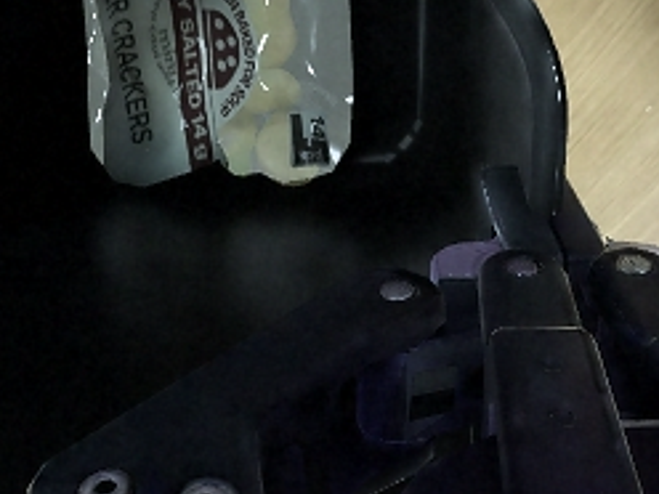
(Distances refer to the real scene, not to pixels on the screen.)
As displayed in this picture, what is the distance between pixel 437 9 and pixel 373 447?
19.4cm

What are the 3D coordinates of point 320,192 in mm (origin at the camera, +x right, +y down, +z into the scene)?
(-3, -19, 314)

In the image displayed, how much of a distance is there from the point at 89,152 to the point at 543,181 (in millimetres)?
221

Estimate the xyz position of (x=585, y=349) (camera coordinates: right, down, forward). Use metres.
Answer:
(0.028, 0.011, 0.100)

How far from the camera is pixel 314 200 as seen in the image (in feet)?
1.023

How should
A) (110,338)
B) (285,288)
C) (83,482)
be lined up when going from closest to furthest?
(83,482)
(110,338)
(285,288)

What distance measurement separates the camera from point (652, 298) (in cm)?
11.8

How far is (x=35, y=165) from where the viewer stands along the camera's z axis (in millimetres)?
328

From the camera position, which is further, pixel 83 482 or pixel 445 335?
pixel 445 335

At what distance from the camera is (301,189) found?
31.5 centimetres

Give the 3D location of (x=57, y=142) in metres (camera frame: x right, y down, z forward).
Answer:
(-0.097, -0.038, 0.330)

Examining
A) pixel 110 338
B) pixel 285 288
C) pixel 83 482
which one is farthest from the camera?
pixel 285 288

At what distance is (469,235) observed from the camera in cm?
25.0

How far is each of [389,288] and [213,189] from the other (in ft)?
0.673

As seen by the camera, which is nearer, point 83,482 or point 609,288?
point 83,482

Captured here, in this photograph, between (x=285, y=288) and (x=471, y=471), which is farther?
(x=285, y=288)

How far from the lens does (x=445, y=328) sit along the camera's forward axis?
12.2 centimetres

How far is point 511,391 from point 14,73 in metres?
0.270

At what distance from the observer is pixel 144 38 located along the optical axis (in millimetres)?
286

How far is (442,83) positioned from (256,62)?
0.202 feet

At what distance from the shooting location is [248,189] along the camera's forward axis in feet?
1.040

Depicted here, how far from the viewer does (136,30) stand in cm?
28.6
